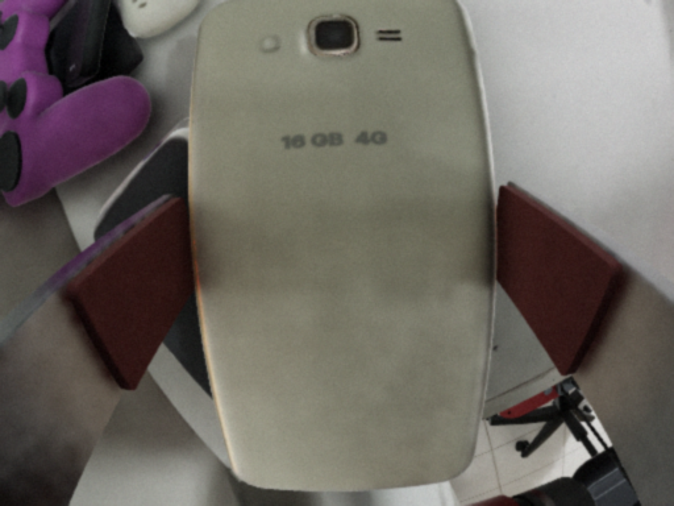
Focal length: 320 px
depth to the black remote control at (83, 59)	10 centimetres.
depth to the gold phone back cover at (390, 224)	7 centimetres.
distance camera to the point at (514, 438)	113 centimetres.
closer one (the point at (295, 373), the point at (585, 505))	The point at (295, 373).
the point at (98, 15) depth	9 centimetres.
